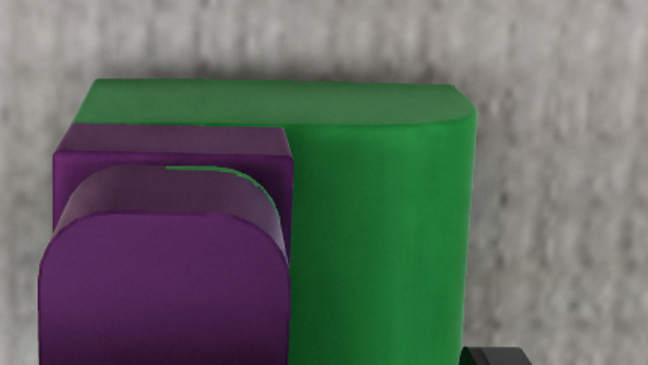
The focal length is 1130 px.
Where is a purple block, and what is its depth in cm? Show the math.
Position in the image: (136, 288)
Edge pixels: (37, 289), (290, 295)
Apparent size = sqrt((290 - 37)**2 + (295 - 289)**2) = 253 px
Actual size ~ 2.8 cm
Distance from the camera = focal length * actual size / apparent size = 1130 * 2.8 / 253 = 12.5 cm
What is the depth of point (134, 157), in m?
0.14
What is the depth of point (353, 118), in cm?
16.5
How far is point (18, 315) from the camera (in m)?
0.21
